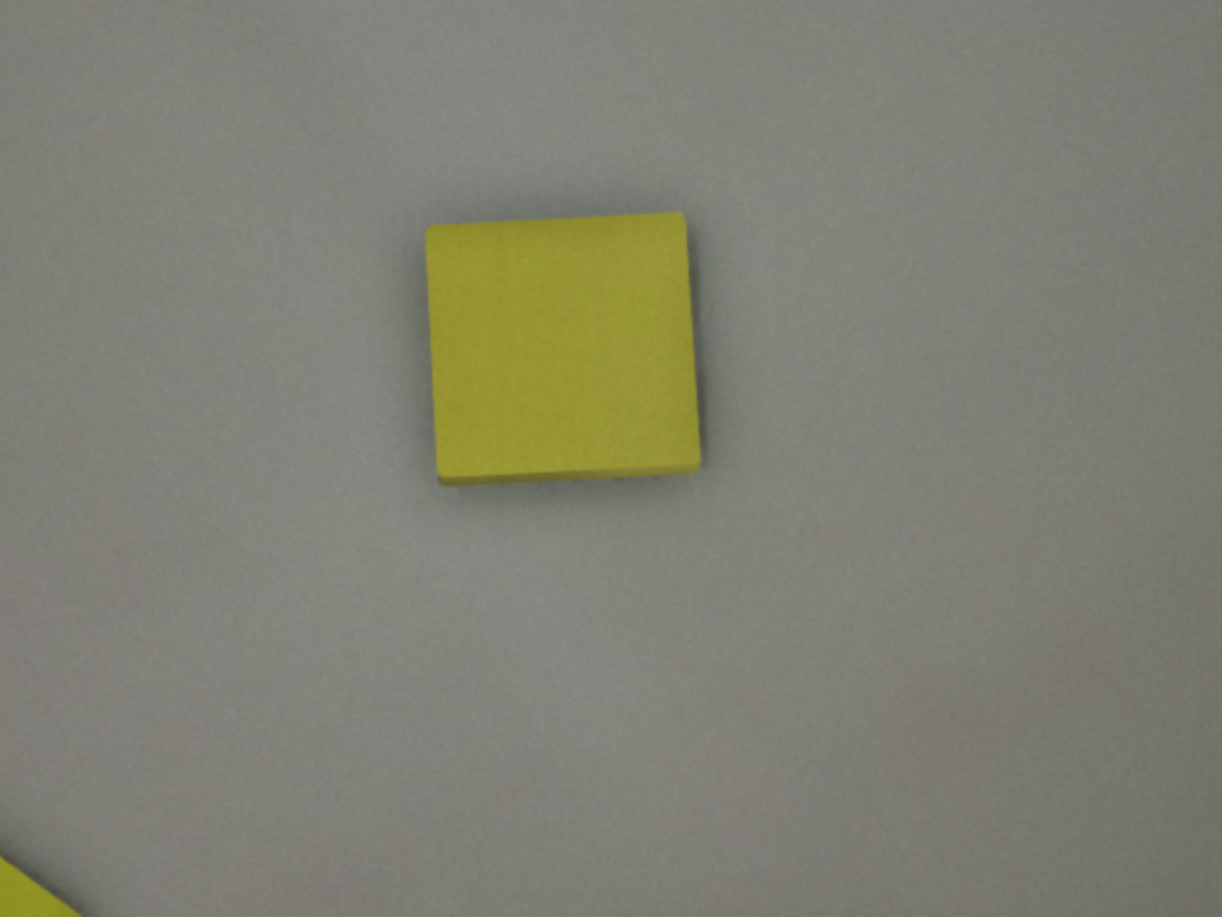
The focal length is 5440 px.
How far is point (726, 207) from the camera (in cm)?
53.2
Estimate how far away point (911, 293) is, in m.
0.530
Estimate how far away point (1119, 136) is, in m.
0.534
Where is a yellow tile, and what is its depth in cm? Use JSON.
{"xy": [518, 394], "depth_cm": 52.4}
